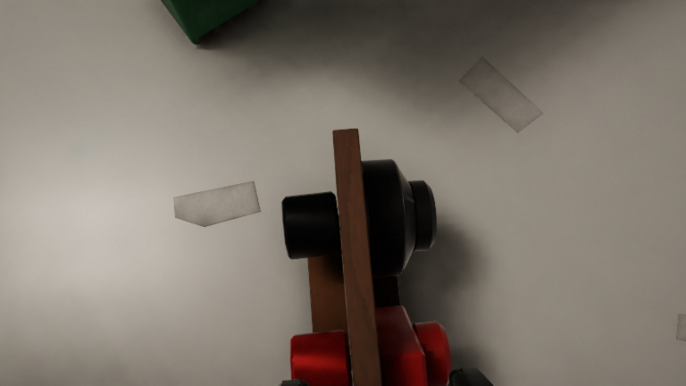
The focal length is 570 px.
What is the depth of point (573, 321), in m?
0.192
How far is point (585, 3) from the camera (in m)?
0.221
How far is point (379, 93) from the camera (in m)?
0.212
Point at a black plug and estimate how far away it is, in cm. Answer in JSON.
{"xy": [312, 216], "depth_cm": 15.2}
